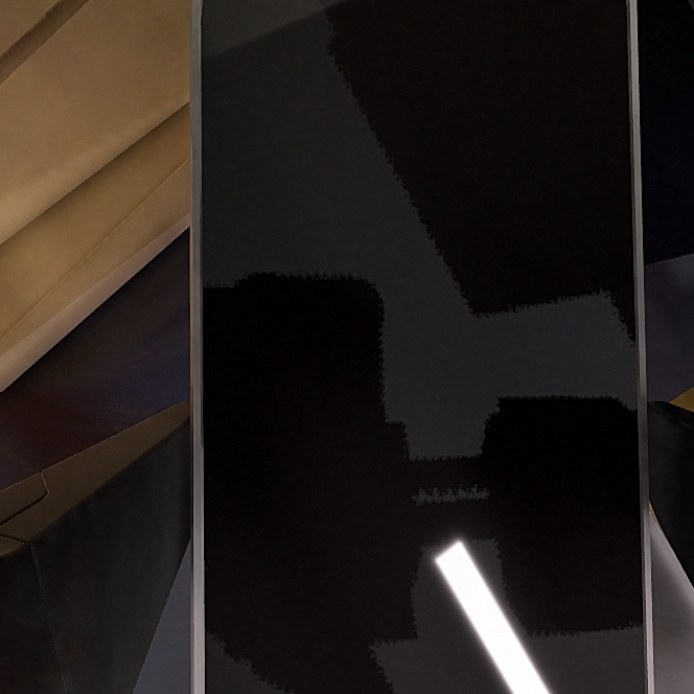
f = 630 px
(1) What's the length of the vector from the point at 154,138 to the point at 251,251?
[a] 0.180 m
[b] 0.113 m
Solution: a
(2) Tell me the distance from the camera to the point at 504,168.
[a] 0.276 m
[b] 0.103 m
[c] 0.168 m
[d] 0.062 m
Solution: b
(3) Depth reading at the point at 78,25?
[a] 0.310 m
[b] 0.536 m
[c] 0.179 m
[d] 0.104 m
Solution: c
(4) What depth does the camera see the point at 264,309 at?
[a] 0.098 m
[b] 0.035 m
[c] 0.164 m
[d] 0.059 m
Solution: a
(5) From the point at 475,333, how far is the point at 78,25?
[a] 0.082 m
[b] 0.152 m
[c] 0.044 m
Solution: b
(6) camera to the point at 475,333 longer than camera to the point at 154,138?
[a] Yes
[b] No
Solution: b
